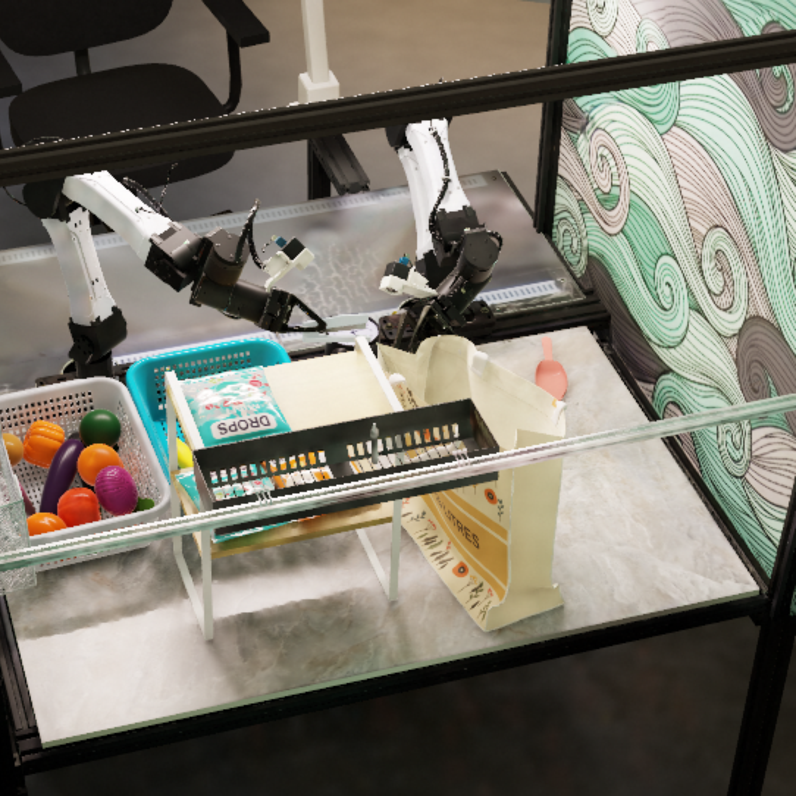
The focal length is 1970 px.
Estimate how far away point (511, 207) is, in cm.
378.3
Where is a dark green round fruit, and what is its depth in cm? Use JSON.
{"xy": [90, 428], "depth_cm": 314.4}
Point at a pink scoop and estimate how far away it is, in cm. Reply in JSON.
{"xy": [557, 376], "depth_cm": 338.0}
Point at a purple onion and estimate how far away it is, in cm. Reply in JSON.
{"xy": [118, 498], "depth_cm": 303.2}
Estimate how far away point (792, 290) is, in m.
2.83
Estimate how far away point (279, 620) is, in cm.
293.7
